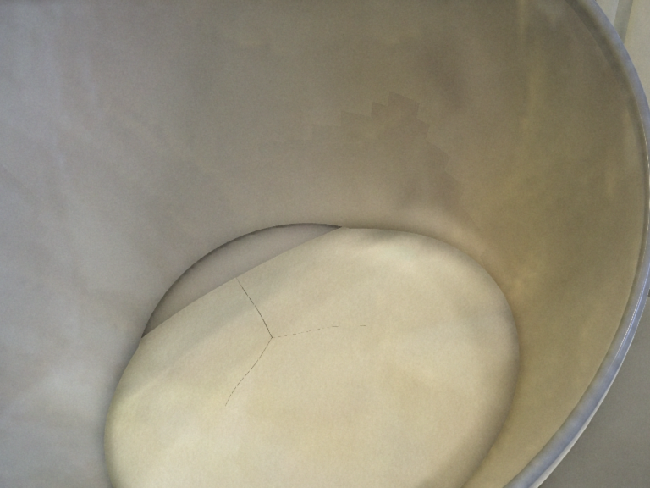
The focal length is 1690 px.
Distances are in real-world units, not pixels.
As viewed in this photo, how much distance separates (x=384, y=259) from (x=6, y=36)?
0.074 m

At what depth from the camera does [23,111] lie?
28.4cm

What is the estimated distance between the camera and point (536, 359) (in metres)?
0.261

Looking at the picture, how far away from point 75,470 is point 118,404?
0.018 meters

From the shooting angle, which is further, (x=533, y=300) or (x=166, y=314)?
(x=166, y=314)

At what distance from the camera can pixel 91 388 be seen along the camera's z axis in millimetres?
289

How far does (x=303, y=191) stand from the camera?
0.302m

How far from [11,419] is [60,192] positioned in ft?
0.137

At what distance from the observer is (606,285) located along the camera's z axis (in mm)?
244

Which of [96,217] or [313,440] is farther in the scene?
[96,217]

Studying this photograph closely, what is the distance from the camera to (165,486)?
27.1 cm

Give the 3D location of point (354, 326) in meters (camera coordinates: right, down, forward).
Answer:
(0.005, 0.014, 0.281)

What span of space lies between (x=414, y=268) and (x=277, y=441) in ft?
0.129

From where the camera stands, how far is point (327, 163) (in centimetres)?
29.9

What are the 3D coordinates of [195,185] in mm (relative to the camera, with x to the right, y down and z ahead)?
(-23, -10, 301)

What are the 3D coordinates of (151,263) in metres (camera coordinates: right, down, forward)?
(-0.031, 0.003, 0.301)

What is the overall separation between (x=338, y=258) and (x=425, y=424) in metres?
0.043

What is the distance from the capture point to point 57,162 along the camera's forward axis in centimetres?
29.0

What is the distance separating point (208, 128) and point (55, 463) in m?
0.066

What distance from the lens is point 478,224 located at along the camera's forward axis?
0.283 metres

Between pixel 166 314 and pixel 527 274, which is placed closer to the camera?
pixel 527 274
